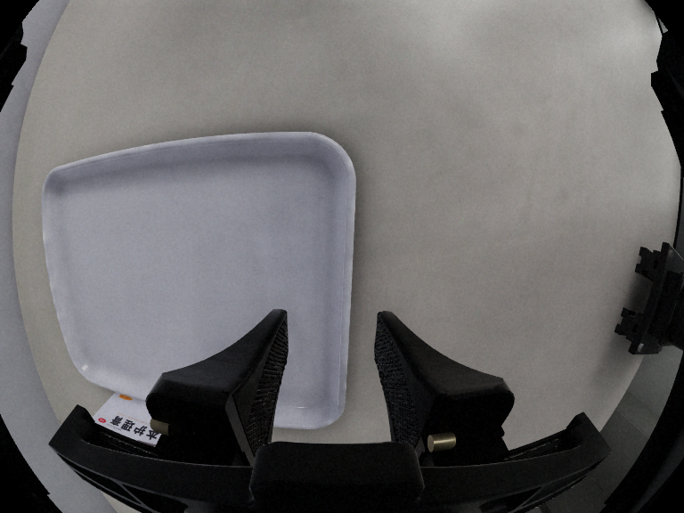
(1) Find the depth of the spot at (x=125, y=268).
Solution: 15.4 cm
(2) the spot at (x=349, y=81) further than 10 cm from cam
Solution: Yes
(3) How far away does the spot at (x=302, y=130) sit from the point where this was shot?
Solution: 14.7 cm
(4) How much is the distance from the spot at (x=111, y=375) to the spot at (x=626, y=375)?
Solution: 63.0 cm
